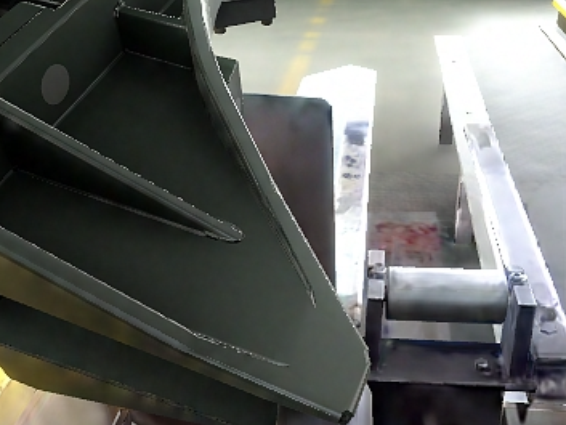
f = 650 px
- Given the silver roller at (443,291) and point (18,318), return the one farther from the camera.
= silver roller at (443,291)
- What is the direct line distance between the silver roller at (443,291) and point (438,345)? (Unit: centimetres) Digits only.
= 9.1
- Which would the camera see as farther away: point (480,125) or point (292,125)?
= point (480,125)
- Need depth of the metal rails at (510,217) from the camera. (Unit: centimetres) Digits only.
= 79.1
- hey which is further back, point (283,366) or point (319,149)
= point (319,149)
- quick check: point (201,204) or point (438,345) closer to cam?
= point (201,204)
- dist point (18,318) to the metal rails at (510,217)? (Unit: centimetres) Digits only.
= 73.9
